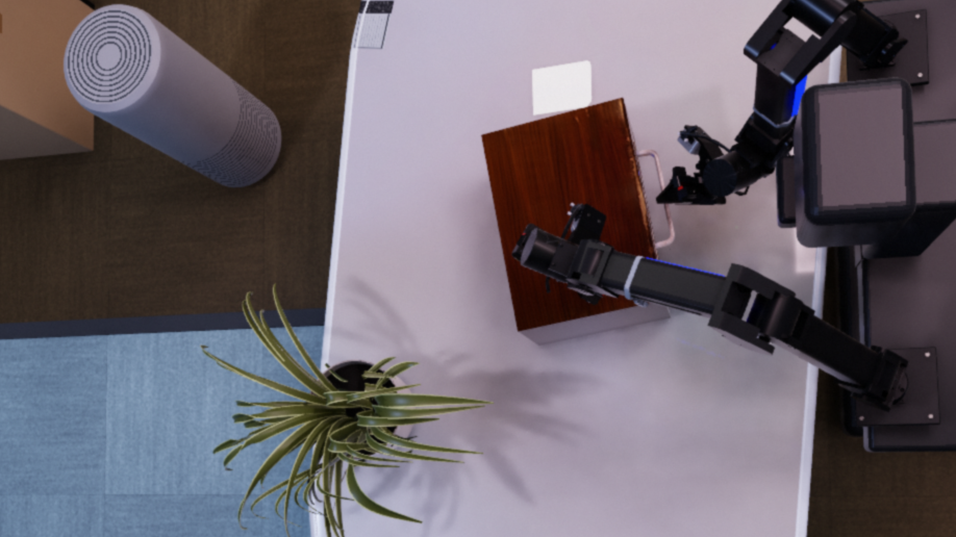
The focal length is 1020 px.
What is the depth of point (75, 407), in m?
3.048
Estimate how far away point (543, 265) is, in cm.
151.8
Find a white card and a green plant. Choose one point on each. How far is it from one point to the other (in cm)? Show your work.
White card: pixel (574, 76), depth ≈ 196.8 cm
Green plant: pixel (362, 401), depth ≈ 182.5 cm
Offset across the image ≈ 73.7 cm
Depth offset = 196.8 - 182.5 = 14.3 cm
Total distance = √(offset across the image² + depth offset²) = √(73.7² + 14.3²) = 75.1 cm
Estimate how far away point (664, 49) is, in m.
1.929
